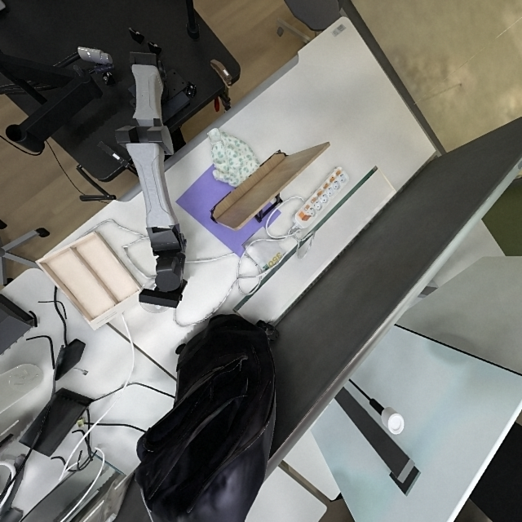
Operator: Need the wooden tray at (90, 257)'s length. In cm, please. Roughly is fine.
Robot: 28
Operator: Let me know the depth of the clear container at (22, 381). In cm, please. Roughly is fine.
Robot: 56
Operator: what is distance between the clear container at (22, 381) and the black backpack at (212, 475)
In cm, please. Roughly is fine.
Robot: 70
Operator: how far apart the brown wooden board at (276, 170) and the black adapter box at (61, 409)
In cm, please. Roughly is fine.
Robot: 111
Operator: Camera-to-wooden tray at (90, 257) range in cm? Roughly is fine.
Robot: 64
